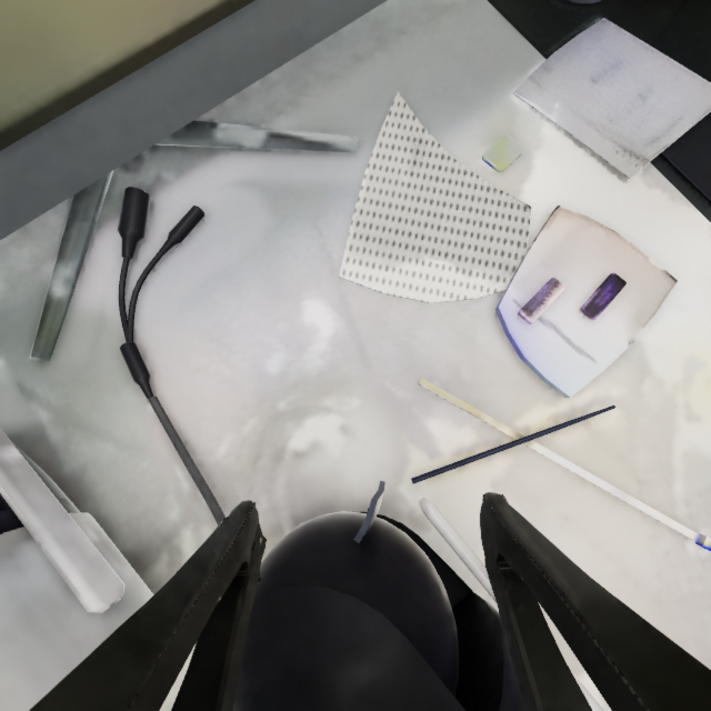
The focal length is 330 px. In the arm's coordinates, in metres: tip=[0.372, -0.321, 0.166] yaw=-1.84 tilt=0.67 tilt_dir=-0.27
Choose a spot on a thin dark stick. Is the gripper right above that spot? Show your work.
Thin dark stick: pixel (511, 446)
Going straight down, the gripper lands at: (364, 458)
Offset right in the picture: about 0.099 m
Offset up in the picture: about 0.006 m
Picture right, in the arm's axes = (cos(yaw), sin(yaw)) = (cos(-1.84), sin(-1.84)) = (-0.266, -0.964)
Picture up, in the arm's axes = (-sin(yaw), cos(yaw)) = (0.964, -0.266)
Move = offset right * picture right + offset up * picture up = 0.099 * (-0.266, -0.964) + 0.006 * (0.964, -0.266) = (-0.021, -0.097) m
New position = tip + move = (0.372, -0.321) + (-0.021, -0.097) = (0.351, -0.418) m
Distance to move = sqrt((-0.021)^2 + (-0.097)^2) = 0.099 m
Lined up (within 0.02 m)? 0.099 >= 0.02, so no
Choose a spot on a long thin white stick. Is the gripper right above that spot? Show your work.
Long thin white stick: pixel (659, 517)
Going straight down, the gripper lands at: (364, 458)
Offset right in the picture: about 0.190 m
Offset up in the picture: about -0.043 m
Picture right, in the arm's axes = (cos(yaw), sin(yaw)) = (cos(-1.84), sin(-1.84)) = (-0.266, -0.964)
Picture up, in the arm's axes = (-sin(yaw), cos(yaw)) = (0.964, -0.266)
Move = offset right * picture right + offset up * picture up = 0.190 * (-0.266, -0.964) + (-0.043) * (0.964, -0.266) = (-0.092, -0.172) m
New position = tip + move = (0.372, -0.321) + (-0.092, -0.172) = (0.280, -0.493) m
Distance to move = sqrt((-0.092)^2 + (-0.172)^2) = 0.195 m
Lined up (within 0.02 m)? 0.195 >= 0.02, so no
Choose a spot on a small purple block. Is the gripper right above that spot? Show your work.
Small purple block: pixel (530, 311)
Going straight down, the gripper lands at: (364, 458)
Offset right in the picture: about 0.122 m
Offset up in the picture: about 0.097 m
Picture right, in the arm's axes = (cos(yaw), sin(yaw)) = (cos(-1.84), sin(-1.84)) = (-0.266, -0.964)
Picture up, in the arm's axes = (-sin(yaw), cos(yaw)) = (0.964, -0.266)
Move = offset right * picture right + offset up * picture up = 0.122 * (-0.266, -0.964) + 0.097 * (0.964, -0.266) = (0.061, -0.143) m
New position = tip + move = (0.372, -0.321) + (0.061, -0.143) = (0.433, -0.464) m
Distance to move = sqrt(0.061^2 + (-0.143)^2) = 0.155 m
Lined up (within 0.02 m)? 0.155 >= 0.02, so no
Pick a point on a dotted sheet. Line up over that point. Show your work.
Dotted sheet: pixel (404, 197)
Going straight down, the gripper lands at: (364, 458)
Offset right in the picture: about 0.041 m
Offset up in the picture: about 0.199 m
Picture right, in the arm's axes = (cos(yaw), sin(yaw)) = (cos(-1.84), sin(-1.84)) = (-0.266, -0.964)
Picture up, in the arm's axes = (-sin(yaw), cos(yaw)) = (0.964, -0.266)
Move = offset right * picture right + offset up * picture up = 0.041 * (-0.266, -0.964) + 0.199 * (0.964, -0.266) = (0.181, -0.092) m
New position = tip + move = (0.372, -0.321) + (0.181, -0.092) = (0.553, -0.413) m
Distance to move = sqrt(0.181^2 + (-0.092)^2) = 0.203 m
Already lined up (within 0.02 m)? 0.203 >= 0.02, so no
